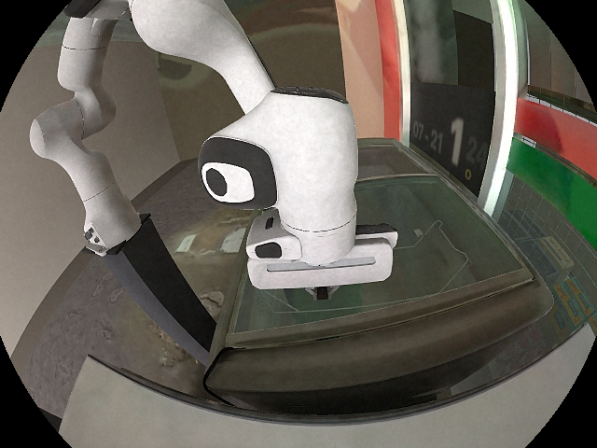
Q1. From where this photo was taken, how far away is the spot at (x=240, y=173)?
A1. 19.0 centimetres.

Q2. is the spot at (x=229, y=154) further away than 30 centimetres from cam
Answer yes or no.
A2. No.

Q3. For the log: distance between the spot at (x=240, y=173) and the spot at (x=229, y=154)?
A3. 2.0 centimetres.

Q4. Work out how far the spot at (x=312, y=133) is from the camera's viewpoint.
A4. 16.0 centimetres.

Q5. Find the distance between the spot at (x=262, y=146) and the camera.
A5. 18.3 centimetres.

Q6. Does the spot at (x=184, y=56) sit beyond the 50 centimetres mark from the camera? Answer yes or no.
A6. No.

Q7. depth of the spot at (x=284, y=423)
A7. 14.5 centimetres.

Q8. Report the depth value at the spot at (x=307, y=337).
A8. 30.7 centimetres.

